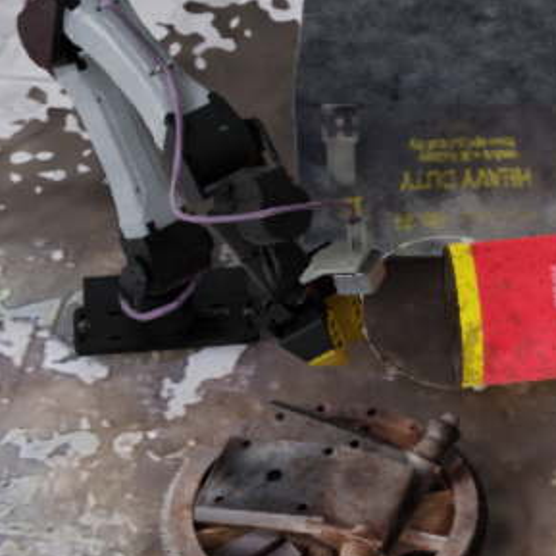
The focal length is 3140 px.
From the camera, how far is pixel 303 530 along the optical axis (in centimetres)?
304.3

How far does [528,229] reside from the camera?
11.192 feet

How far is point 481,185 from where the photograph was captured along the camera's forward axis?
3.376 metres

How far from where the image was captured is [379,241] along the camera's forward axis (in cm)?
343.7

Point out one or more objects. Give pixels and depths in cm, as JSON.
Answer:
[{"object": "rusty metal bracket", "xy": [353, 478], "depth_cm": 307.7}, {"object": "red can", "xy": [547, 320], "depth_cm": 319.0}]

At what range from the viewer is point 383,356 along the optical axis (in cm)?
330.6

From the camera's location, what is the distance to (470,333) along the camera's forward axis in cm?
318.9

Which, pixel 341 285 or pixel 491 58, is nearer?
pixel 341 285

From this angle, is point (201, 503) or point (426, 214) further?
point (426, 214)

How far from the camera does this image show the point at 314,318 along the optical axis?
309.4cm

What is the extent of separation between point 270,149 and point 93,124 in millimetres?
248

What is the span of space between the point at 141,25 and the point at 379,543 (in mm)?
574

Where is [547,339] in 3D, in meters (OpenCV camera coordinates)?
(0.275, 0.063, 3.196)

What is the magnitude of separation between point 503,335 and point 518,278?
2.41 inches

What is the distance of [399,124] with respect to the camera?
3.331 metres

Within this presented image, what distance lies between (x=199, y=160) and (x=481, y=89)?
40.2 cm

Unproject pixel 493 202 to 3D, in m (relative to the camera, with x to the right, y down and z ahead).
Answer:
(0.233, -0.081, 3.391)
